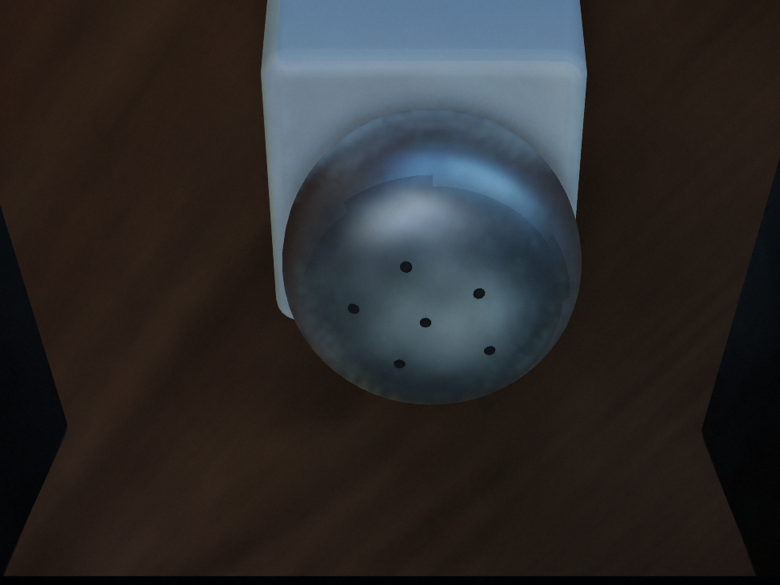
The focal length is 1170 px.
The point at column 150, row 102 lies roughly 8.7cm from the fingertips.
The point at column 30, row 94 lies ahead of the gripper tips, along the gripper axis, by 7.8cm.
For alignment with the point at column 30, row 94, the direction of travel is left.
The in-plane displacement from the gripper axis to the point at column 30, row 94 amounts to 5.1cm left and 1.7cm down.
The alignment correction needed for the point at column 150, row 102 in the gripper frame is 3.5cm left and 1.8cm down.
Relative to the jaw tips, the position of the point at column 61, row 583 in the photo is lower.
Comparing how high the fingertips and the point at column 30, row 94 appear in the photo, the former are lower.
